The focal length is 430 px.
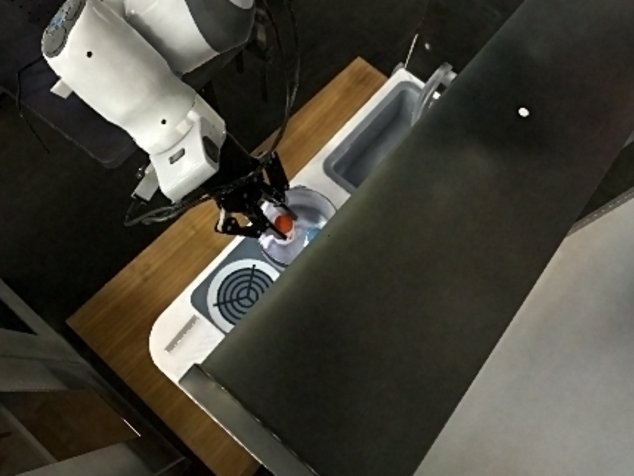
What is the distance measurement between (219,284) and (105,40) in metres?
0.358

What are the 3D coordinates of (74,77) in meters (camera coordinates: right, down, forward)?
(-0.224, -0.148, 0.402)

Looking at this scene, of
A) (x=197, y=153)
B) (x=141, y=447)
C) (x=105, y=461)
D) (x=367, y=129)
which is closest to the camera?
(x=197, y=153)

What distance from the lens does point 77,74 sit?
39.9 cm

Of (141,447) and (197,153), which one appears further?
(141,447)

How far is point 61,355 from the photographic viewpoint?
50.24 inches

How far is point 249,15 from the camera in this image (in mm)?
451

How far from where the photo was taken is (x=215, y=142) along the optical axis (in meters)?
0.470

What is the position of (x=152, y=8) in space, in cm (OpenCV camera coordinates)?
(-16.4, -23.1, 43.4)

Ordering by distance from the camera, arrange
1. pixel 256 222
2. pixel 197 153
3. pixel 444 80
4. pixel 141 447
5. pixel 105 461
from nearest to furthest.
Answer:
1. pixel 444 80
2. pixel 197 153
3. pixel 256 222
4. pixel 105 461
5. pixel 141 447

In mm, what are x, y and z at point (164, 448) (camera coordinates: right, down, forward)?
(-441, 611, 1252)

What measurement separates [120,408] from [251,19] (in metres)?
1.195

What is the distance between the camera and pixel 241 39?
1.518ft

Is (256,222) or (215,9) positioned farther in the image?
(256,222)

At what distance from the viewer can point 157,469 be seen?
1.087m

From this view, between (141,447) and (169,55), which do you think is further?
(141,447)

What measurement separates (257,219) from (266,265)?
0.106 m

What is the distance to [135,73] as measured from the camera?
1.353ft

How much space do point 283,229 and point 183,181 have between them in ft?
0.651

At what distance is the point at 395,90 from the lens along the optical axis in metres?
0.777

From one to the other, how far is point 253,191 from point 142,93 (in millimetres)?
186

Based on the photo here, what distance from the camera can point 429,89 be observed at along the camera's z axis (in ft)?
1.356

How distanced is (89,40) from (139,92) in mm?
57
